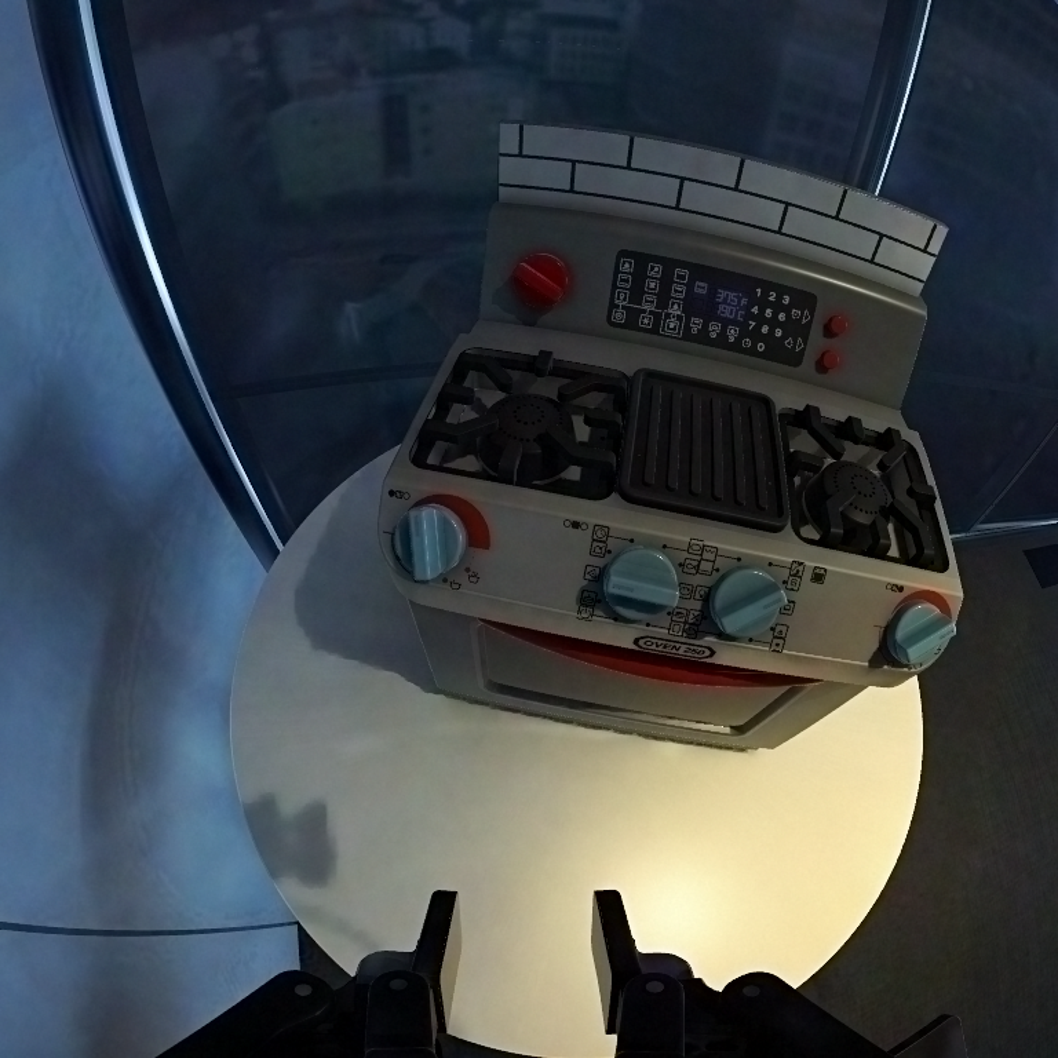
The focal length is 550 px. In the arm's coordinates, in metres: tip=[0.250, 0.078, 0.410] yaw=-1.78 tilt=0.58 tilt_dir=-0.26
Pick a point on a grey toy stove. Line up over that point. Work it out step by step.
Grey toy stove: pixel (659, 566)
Spot straight below the gripper: (515, 885)
Error right in the image ≈ 0.073 m
Error up in the image ≈ 0.164 m
Image right, in the arm's axes = (cos(yaw), sin(yaw)) = (cos(-1.78), sin(-1.78)) = (-0.208, -0.978)
Image up, in the arm's axes = (-sin(yaw), cos(yaw)) = (0.978, -0.208)
Move = error right × image right + error up × image up = 0.073 × (-0.208, -0.978) + 0.164 × (0.978, -0.208) = (0.145, -0.106) m
Target = tip + move = (0.250, 0.078) + (0.145, -0.106) = (0.395, -0.028) m
Distance to move = √(0.145² + (-0.106)²) = 0.180 m
Lined up already (within 0.02 m)? 0.180 ≥ 0.02, so no
